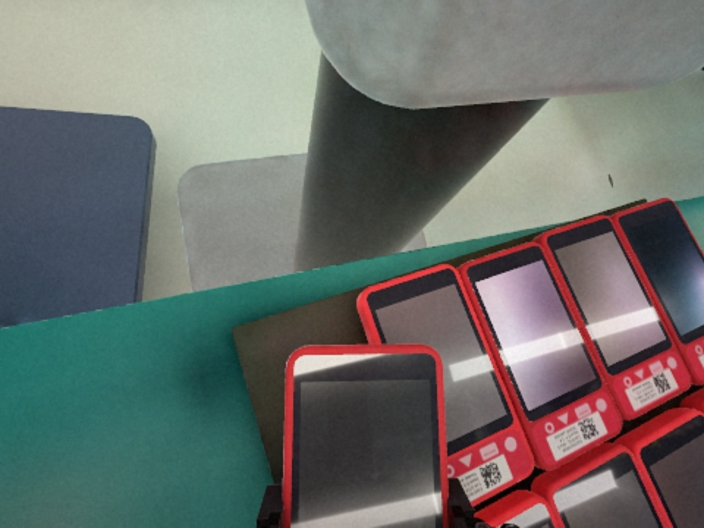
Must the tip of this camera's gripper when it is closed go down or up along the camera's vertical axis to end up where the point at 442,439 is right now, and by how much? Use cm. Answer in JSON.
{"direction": "up", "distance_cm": 2.8}

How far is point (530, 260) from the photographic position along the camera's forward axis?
231 millimetres

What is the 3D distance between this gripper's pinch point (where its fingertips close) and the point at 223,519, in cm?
8.4

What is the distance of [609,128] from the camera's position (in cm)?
135.0

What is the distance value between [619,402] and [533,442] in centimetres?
6.3

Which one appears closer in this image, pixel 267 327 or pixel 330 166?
pixel 267 327

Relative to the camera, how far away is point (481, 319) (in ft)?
0.70

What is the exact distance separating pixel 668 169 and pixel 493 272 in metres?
1.59

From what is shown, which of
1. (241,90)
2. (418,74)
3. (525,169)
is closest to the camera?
(418,74)

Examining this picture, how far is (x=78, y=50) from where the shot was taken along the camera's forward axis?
1058 millimetres

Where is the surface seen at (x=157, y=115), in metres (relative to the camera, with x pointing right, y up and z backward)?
(-0.519, 0.400, -1.047)

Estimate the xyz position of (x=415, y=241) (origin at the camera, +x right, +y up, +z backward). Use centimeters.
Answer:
(13.7, 4.8, -80.2)

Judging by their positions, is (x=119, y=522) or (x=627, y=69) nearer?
(x=627, y=69)

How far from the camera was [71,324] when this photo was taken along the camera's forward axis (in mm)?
203

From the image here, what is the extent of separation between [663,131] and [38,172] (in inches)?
76.41

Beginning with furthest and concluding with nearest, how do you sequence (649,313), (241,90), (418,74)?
(241,90)
(649,313)
(418,74)

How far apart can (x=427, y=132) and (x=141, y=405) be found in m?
0.20

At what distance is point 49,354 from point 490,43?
9.35 inches

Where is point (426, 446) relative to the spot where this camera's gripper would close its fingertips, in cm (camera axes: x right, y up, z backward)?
(2.3, 2.5, 1.0)

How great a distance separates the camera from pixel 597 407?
0.21 m

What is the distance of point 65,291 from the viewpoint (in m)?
0.75

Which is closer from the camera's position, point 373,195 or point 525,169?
point 373,195

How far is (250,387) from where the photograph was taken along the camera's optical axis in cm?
20.2

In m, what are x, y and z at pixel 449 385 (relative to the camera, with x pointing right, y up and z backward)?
(0.052, -0.064, -0.200)

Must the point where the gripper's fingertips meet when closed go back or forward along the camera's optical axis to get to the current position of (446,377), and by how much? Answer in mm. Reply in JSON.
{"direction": "forward", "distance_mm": 47}

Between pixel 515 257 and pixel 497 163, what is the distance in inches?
43.32

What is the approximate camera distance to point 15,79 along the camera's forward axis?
1.00m
